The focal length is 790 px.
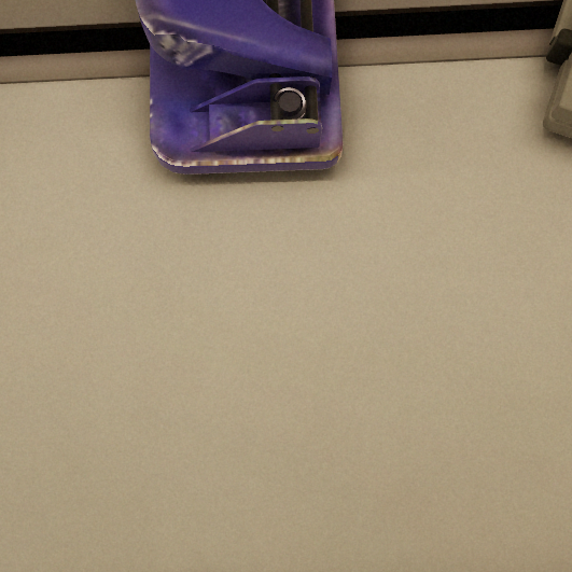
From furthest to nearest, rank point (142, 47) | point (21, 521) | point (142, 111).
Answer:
1. point (142, 47)
2. point (142, 111)
3. point (21, 521)

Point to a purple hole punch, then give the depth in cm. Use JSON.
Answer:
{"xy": [262, 100], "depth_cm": 20.0}

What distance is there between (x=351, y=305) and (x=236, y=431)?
4.3 centimetres

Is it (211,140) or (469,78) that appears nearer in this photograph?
(211,140)

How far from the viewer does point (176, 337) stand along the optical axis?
7.89 inches

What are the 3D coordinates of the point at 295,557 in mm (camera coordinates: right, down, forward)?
(2, 64, 189)

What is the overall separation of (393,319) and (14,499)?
104mm

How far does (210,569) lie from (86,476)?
3.7 centimetres

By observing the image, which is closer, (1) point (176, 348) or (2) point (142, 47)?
(1) point (176, 348)

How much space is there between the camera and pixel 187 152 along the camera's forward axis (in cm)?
20.2

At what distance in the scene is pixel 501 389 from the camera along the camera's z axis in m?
0.199

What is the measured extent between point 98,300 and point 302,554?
0.080 m

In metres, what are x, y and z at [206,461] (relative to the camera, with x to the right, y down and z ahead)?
(-0.019, 0.043, 0.194)

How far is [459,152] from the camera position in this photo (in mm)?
214

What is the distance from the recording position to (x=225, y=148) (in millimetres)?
200

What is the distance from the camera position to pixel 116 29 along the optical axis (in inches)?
13.47

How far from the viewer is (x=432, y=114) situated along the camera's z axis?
0.216 m

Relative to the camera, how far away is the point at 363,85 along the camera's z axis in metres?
0.218
